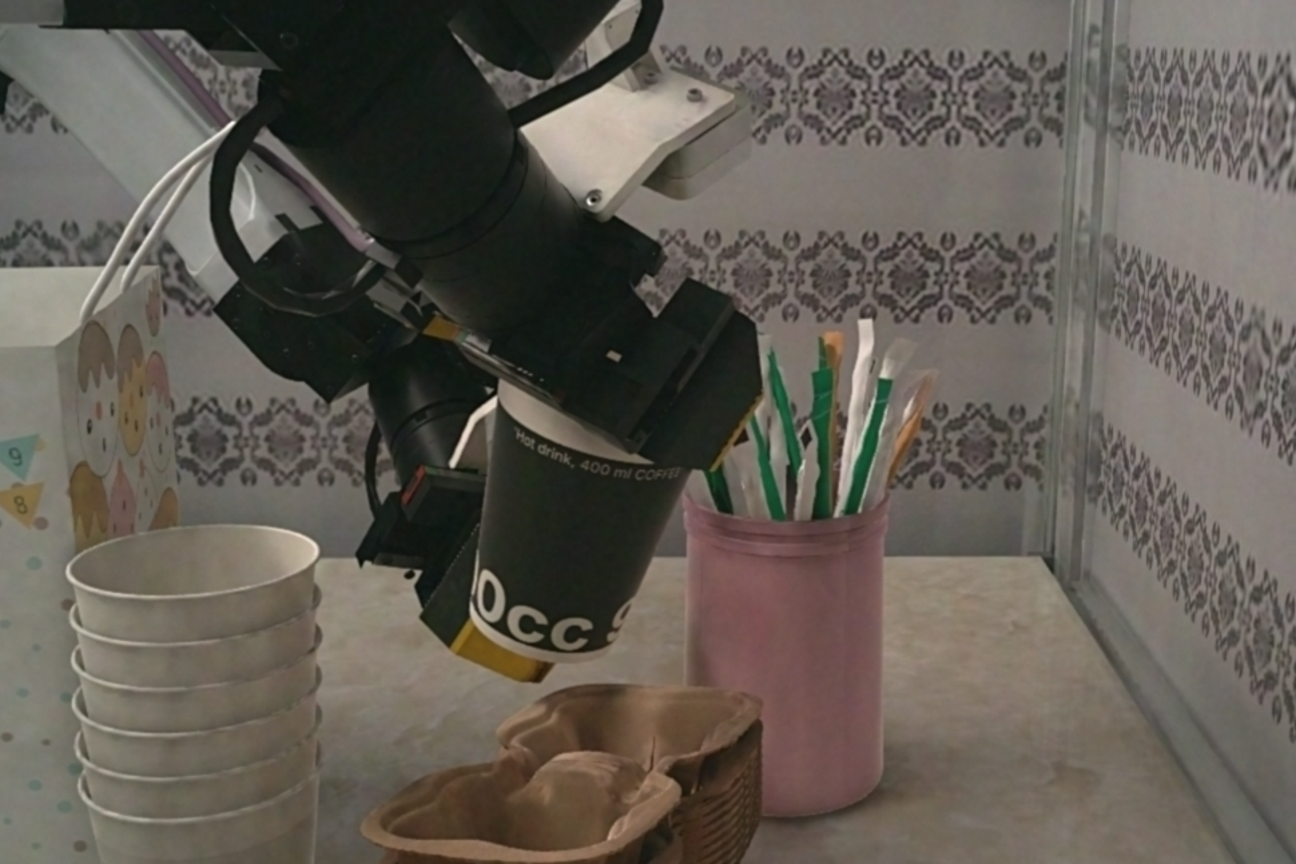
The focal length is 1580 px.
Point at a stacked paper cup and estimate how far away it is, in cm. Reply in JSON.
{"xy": [186, 570], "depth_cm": 61.7}
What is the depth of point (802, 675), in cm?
76.7
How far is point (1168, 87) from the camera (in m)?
1.019
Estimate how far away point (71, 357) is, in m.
0.588
